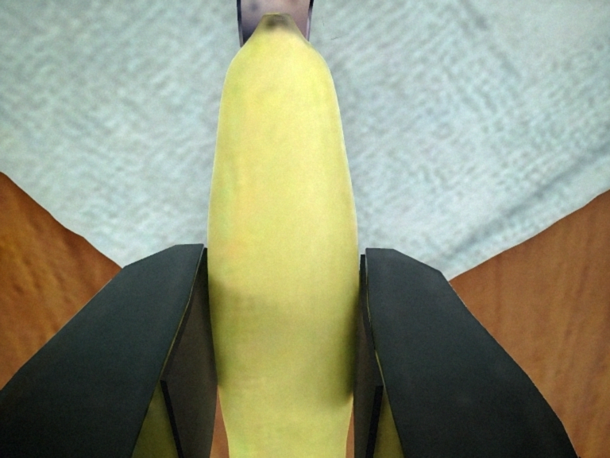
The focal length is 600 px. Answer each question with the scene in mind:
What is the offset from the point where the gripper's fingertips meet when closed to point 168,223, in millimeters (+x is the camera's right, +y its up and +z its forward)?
(-24, 13, 21)

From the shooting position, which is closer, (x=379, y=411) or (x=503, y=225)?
(x=379, y=411)

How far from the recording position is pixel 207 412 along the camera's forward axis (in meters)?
0.083

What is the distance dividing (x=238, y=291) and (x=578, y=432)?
123 millimetres

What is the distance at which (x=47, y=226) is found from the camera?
0.407 feet

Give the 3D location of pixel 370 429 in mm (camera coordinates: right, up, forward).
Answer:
(7, -22, 66)

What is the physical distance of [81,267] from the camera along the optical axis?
0.426 feet

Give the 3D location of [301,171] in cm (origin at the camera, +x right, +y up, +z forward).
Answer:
(0.0, 0.7, 7.0)

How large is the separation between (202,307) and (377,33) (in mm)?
53

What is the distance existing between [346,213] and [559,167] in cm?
5.7

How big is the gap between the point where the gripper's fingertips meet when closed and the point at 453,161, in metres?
0.042

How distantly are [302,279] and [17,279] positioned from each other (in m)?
0.084

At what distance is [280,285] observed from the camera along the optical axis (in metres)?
0.078

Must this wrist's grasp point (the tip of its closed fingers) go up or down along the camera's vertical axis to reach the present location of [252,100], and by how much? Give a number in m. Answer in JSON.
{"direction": "up", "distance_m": 0.027}

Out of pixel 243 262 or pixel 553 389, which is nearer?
pixel 243 262

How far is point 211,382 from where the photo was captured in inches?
3.46

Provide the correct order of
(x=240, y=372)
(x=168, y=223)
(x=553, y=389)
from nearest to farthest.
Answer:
(x=240, y=372) → (x=168, y=223) → (x=553, y=389)

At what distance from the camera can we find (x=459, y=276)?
5.18 inches

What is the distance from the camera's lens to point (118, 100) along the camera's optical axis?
0.341 feet

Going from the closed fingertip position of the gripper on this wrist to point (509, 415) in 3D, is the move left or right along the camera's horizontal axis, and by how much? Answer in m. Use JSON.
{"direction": "right", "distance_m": 0.023}

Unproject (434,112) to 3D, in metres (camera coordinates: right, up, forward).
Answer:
(0.023, 0.021, 0.105)

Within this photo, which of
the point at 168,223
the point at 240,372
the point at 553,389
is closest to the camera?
the point at 240,372

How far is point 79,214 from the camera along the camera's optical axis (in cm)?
11.6

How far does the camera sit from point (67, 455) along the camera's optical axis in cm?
5.3

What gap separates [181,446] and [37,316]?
0.084 meters

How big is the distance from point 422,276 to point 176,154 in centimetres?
5.2

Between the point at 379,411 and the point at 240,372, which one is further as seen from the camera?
the point at 240,372
